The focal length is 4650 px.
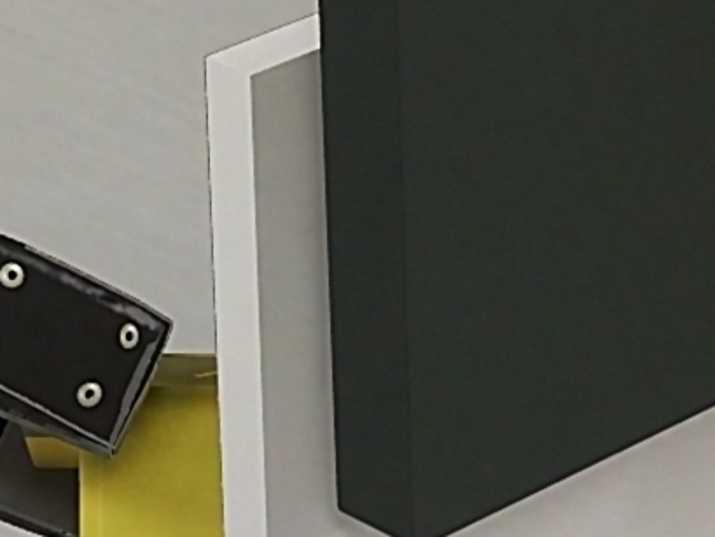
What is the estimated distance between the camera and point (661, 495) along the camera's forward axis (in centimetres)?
45.5

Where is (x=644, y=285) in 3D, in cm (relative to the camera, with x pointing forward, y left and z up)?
(41.9, -2.6, -0.2)

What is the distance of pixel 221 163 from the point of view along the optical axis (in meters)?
0.41

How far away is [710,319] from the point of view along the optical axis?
0.43m

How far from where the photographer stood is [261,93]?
15.73 inches

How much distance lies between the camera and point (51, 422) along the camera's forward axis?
2.790 feet

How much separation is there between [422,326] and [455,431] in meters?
0.01

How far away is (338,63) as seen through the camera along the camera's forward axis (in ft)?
1.29

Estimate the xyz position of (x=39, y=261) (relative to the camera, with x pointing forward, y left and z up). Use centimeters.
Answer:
(84.8, 5.8, 0.1)

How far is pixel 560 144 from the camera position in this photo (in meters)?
0.41

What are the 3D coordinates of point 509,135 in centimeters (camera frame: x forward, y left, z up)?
(40.0, -1.3, 1.1)

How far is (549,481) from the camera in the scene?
418 millimetres

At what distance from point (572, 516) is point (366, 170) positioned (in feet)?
0.21

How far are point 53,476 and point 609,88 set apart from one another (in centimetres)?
54.5

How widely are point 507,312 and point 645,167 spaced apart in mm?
19

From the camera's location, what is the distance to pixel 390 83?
0.39 m
